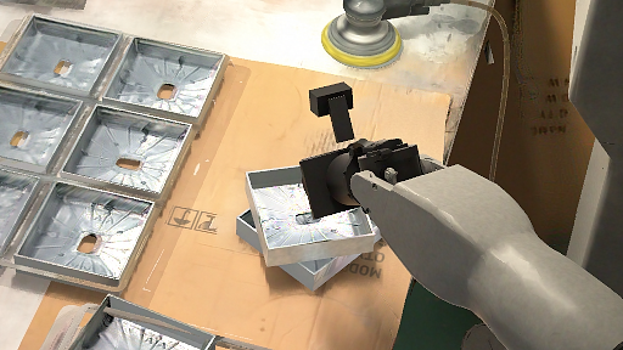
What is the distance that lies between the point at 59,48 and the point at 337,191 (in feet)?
2.07

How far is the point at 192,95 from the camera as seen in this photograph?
6.473ft

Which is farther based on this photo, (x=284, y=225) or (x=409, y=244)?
(x=284, y=225)

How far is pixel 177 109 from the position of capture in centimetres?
195.2

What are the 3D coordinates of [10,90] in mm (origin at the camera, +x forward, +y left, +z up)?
(1936, 398, 112)

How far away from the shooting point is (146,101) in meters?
1.96

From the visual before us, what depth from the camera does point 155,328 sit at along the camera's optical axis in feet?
5.24

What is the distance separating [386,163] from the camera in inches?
57.17

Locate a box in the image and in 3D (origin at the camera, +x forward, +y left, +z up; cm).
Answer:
(146, 55), at (202.4, 22.8, 16.5)

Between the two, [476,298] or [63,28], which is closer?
[476,298]

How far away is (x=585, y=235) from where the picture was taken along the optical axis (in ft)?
5.71

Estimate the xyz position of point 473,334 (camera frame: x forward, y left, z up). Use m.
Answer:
(2.322, -0.257, -0.253)

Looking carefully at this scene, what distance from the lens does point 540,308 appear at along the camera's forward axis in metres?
1.30

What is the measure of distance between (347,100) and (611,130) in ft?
0.94

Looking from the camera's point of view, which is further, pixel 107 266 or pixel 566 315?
pixel 107 266

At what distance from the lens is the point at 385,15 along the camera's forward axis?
2.05 metres

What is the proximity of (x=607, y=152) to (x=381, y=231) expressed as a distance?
30.7cm

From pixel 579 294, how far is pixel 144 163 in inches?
29.41
